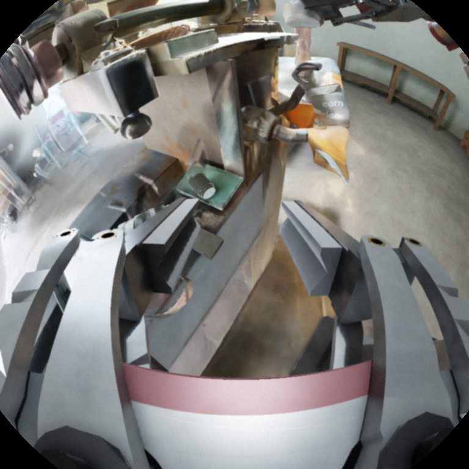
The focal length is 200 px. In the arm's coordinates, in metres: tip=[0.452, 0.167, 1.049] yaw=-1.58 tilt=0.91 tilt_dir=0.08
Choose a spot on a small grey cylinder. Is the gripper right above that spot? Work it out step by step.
Small grey cylinder: at (205, 185)
Spot straight below the gripper: (253, 326)
Offset right in the image ≈ -0.073 m
Offset up in the image ≈ 0.168 m
Image right, in the arm's axes = (cos(yaw), sin(yaw)) = (cos(-1.58), sin(-1.58)) = (-0.009, -1.000)
Image up, in the arm's axes = (-sin(yaw), cos(yaw)) = (1.000, -0.009)
Move = offset right × image right + offset up × image up = -0.073 × (-0.009, -1.000) + 0.168 × (1.000, -0.009) = (0.169, 0.071) m
New position = tip + move = (0.452, 0.167) + (0.169, 0.071) = (0.621, 0.238) m
Distance to move = √(0.169² + 0.071²) = 0.183 m
Lined up (within 0.02 m)? 0.183 ≥ 0.02, so no
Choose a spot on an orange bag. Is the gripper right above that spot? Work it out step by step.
Orange bag: at (327, 143)
Spot straight below the gripper: (253, 326)
Offset right in the image ≈ 0.203 m
Offset up in the image ≈ 0.349 m
Image right, in the arm's axes = (cos(yaw), sin(yaw)) = (cos(-1.58), sin(-1.58)) = (-0.009, -1.000)
Image up, in the arm's axes = (-sin(yaw), cos(yaw)) = (1.000, -0.009)
Move = offset right × image right + offset up × image up = 0.203 × (-0.009, -1.000) + 0.349 × (1.000, -0.009) = (0.347, -0.206) m
New position = tip + move = (0.452, 0.167) + (0.347, -0.206) = (0.799, -0.039) m
Distance to move = √(0.347² + (-0.206)²) = 0.404 m
Lined up (within 0.02 m)? 0.404 ≥ 0.02, so no
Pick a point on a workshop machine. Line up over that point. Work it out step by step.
Workshop machine: at (178, 83)
Spot straight below the gripper: (253, 326)
Offset right in the image ≈ -0.107 m
Offset up in the image ≈ 0.280 m
Image right, in the arm's axes = (cos(yaw), sin(yaw)) = (cos(-1.58), sin(-1.58)) = (-0.009, -1.000)
Image up, in the arm's axes = (-sin(yaw), cos(yaw)) = (1.000, -0.009)
Move = offset right × image right + offset up × image up = -0.107 × (-0.009, -1.000) + 0.280 × (1.000, -0.009) = (0.281, 0.104) m
New position = tip + move = (0.452, 0.167) + (0.281, 0.104) = (0.733, 0.271) m
Distance to move = √(0.281² + 0.104²) = 0.300 m
Lined up before moving (within 0.02 m)? 0.300 ≥ 0.02, so no
